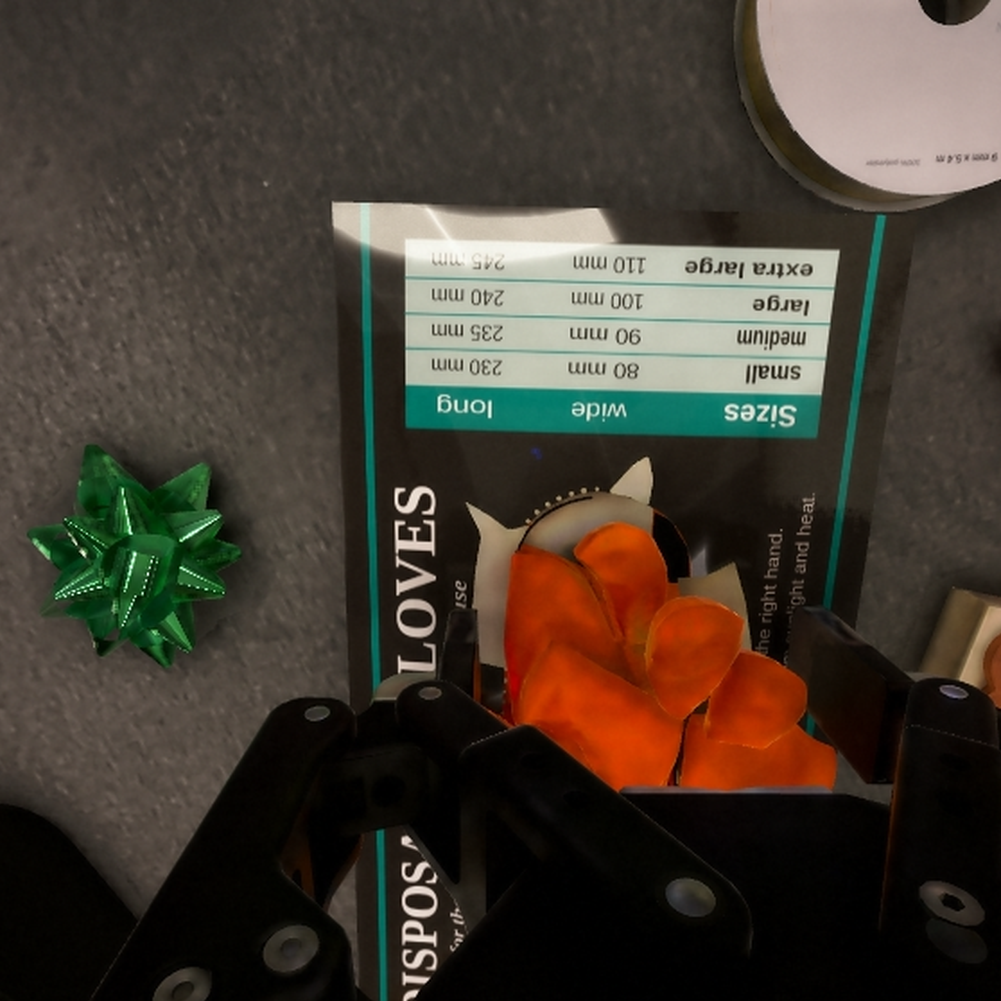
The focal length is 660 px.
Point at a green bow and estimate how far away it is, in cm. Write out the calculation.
Location: (117, 555)
Edges: (86, 624), (194, 466)
Size in pixels = sqrt((194 - 86)^2 + (624 - 466)^2) = 191 px
Actual size: about 6.2 cm
Depth = focal length * actual size / size in pixels = 660 * 6.2 / 191 = 21.4 cm
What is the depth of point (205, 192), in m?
0.198
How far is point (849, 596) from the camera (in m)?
0.164
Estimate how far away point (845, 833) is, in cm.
8.3
